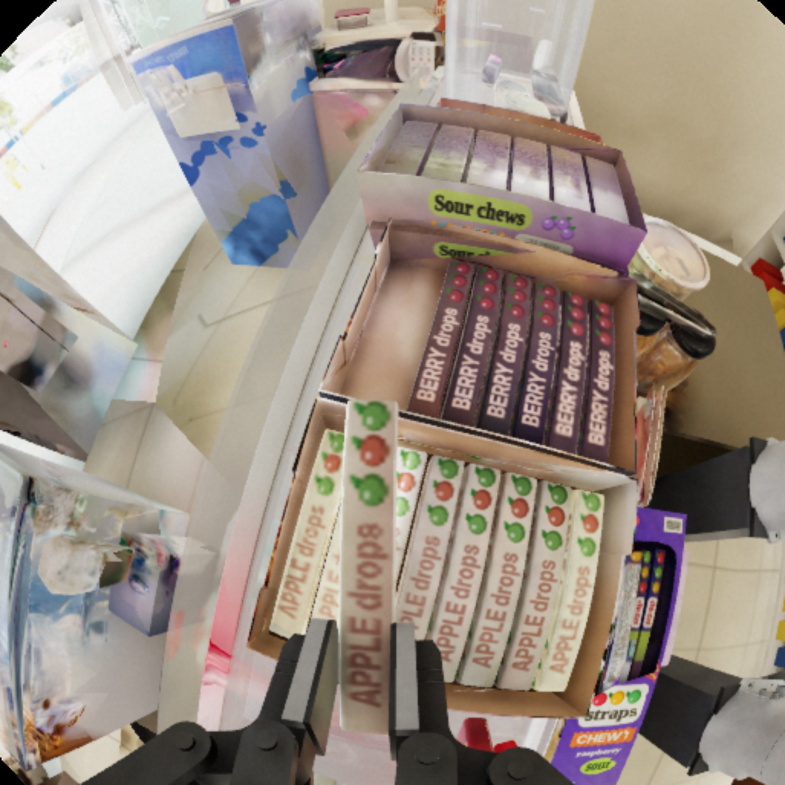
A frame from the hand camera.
Operator: how much sideways and how much vertical for the gripper to target the dark purple candy box @ (488, 285)
Answer in m. Answer in a sentence.
Robot: The move is 0.060 m right and 0.109 m up.
Operator: Along the hand's own axes, what displacement gets it to the big clear jar @ (536, 55) in m? Reply in plain English.
Robot: 0.126 m right, 0.339 m up and 0.210 m forward in the hand's frame.
Operator: In the direction the fingers point, how far is the dark purple candy box @ (488, 285) ahead of the jaws in m? Tell me briefly.
Robot: The dark purple candy box @ (488, 285): 0.146 m.
